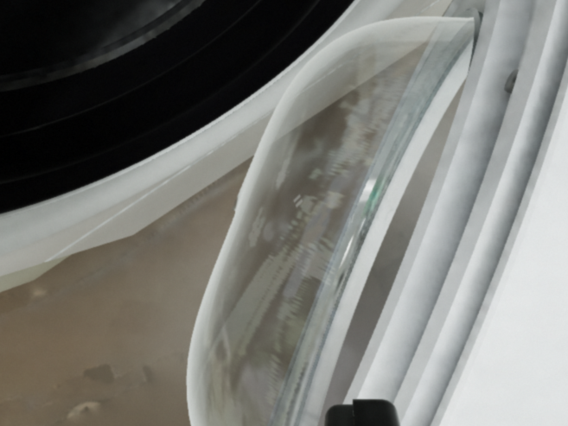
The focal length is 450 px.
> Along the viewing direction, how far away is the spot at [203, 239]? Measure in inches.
That's 37.7in.
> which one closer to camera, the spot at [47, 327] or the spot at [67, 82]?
The spot at [67, 82] is closer.
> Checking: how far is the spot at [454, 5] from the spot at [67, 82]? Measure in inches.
I'd say 16.3in.
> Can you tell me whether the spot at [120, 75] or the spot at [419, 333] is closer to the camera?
The spot at [419, 333].
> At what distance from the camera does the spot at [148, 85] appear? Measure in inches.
It's roughly 22.5in from the lens.
